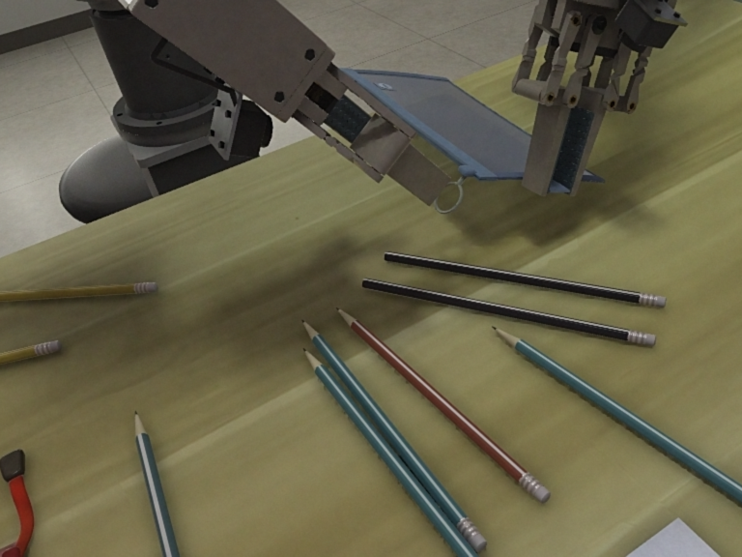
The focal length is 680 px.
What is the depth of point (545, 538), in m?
0.315
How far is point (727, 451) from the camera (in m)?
0.337
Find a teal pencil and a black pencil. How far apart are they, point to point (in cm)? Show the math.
Teal pencil: at (728, 483), depth ≈ 31.6 cm
Black pencil: at (466, 304), depth ≈ 43.2 cm
Offset in the image plane ≈ 13.6 cm
Depth offset = 43.2 - 31.6 = 11.6 cm
Total distance = √(offset in the image plane² + depth offset²) = √(13.6² + 11.6²) = 17.9 cm
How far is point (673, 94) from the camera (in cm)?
61.3
